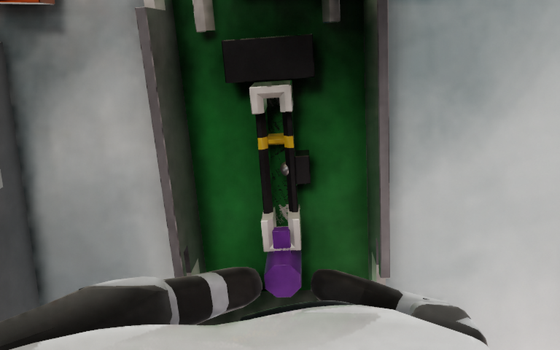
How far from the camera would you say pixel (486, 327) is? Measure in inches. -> Approx. 7.4 in
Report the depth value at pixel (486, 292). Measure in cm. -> Approx. 18.5 cm
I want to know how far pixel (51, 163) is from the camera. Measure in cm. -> Approx. 17.8 cm
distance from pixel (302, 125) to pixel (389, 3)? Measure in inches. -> Approx. 1.9 in
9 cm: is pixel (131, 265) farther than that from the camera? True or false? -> True
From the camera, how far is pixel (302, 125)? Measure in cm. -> Approx. 16.6 cm
